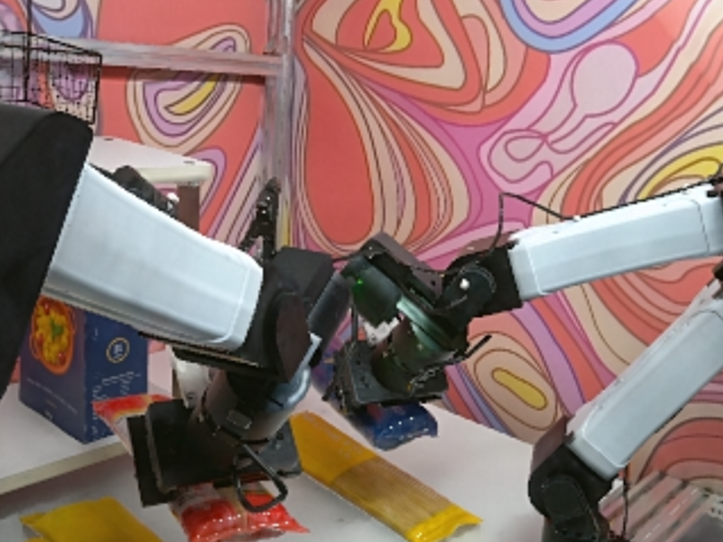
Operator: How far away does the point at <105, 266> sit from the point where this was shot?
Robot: 14.7 in
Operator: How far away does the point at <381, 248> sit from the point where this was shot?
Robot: 29.4 in
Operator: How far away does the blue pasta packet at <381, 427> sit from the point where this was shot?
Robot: 32.8 in
